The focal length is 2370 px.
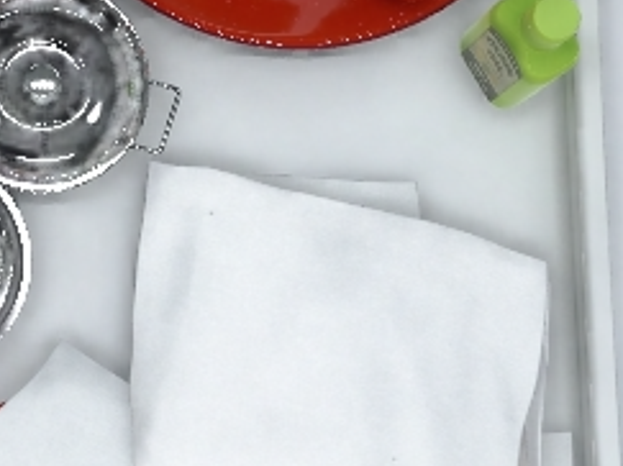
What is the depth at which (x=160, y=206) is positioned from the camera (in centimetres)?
108.3

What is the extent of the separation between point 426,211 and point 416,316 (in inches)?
2.55

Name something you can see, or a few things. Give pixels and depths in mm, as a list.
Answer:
- green bottle [547, 49]: 1036 mm
- white cloth [244, 346]: 1068 mm

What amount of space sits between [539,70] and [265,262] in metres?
0.15

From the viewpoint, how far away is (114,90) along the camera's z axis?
1.06 m

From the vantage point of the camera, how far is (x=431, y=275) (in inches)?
42.64

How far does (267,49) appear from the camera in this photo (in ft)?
3.66

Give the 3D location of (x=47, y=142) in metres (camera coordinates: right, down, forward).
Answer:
(-0.117, -0.040, 1.051)

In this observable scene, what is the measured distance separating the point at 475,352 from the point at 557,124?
0.12 meters

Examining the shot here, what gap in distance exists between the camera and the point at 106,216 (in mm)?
1097

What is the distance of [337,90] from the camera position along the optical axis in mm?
1117

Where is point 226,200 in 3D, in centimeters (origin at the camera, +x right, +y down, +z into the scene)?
(-3.9, -1.5, 108.1)

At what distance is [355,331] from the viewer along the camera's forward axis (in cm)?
106.9

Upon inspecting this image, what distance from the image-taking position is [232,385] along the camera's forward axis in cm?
106.3
